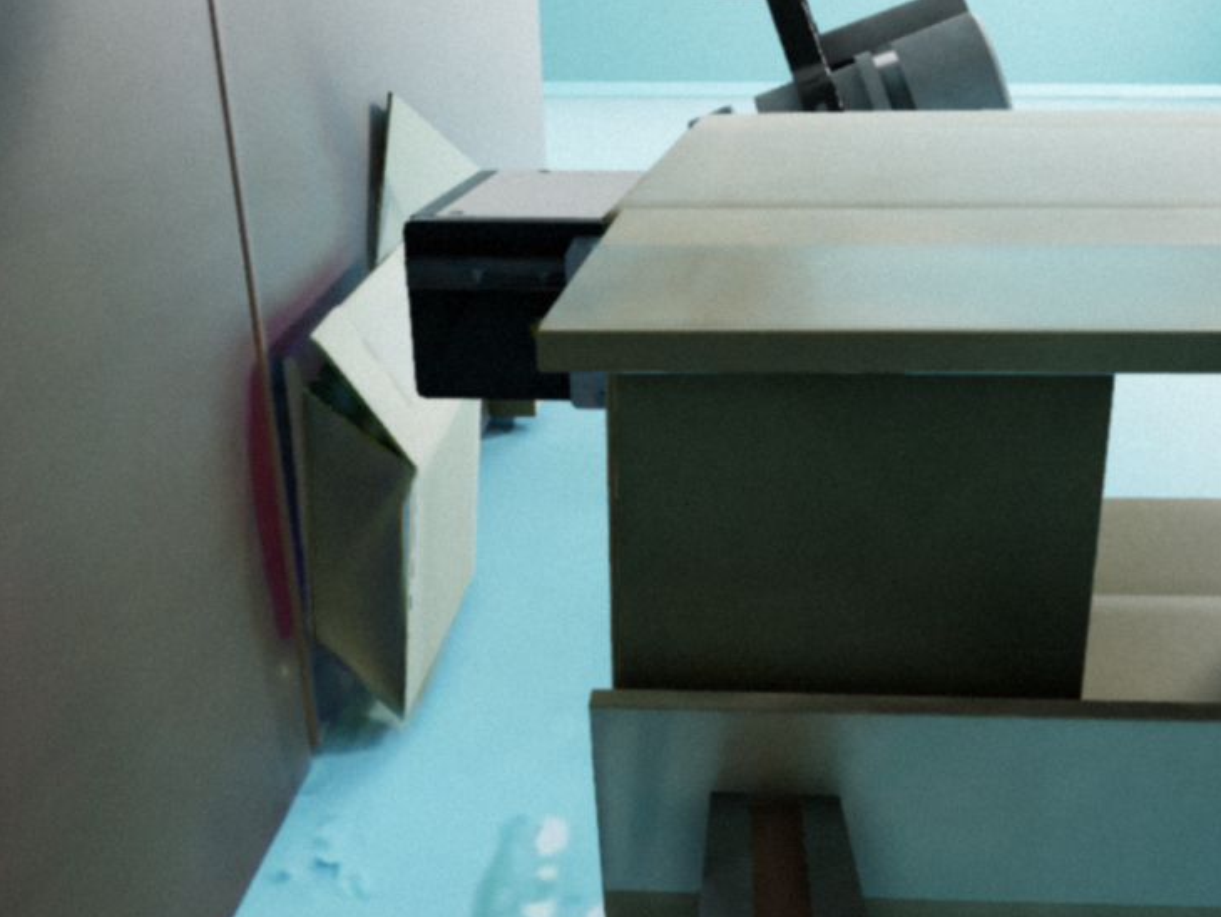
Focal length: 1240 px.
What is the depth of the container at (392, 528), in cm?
67.1
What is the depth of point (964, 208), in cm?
11.0
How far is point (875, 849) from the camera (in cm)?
12.3
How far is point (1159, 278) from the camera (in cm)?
8.2
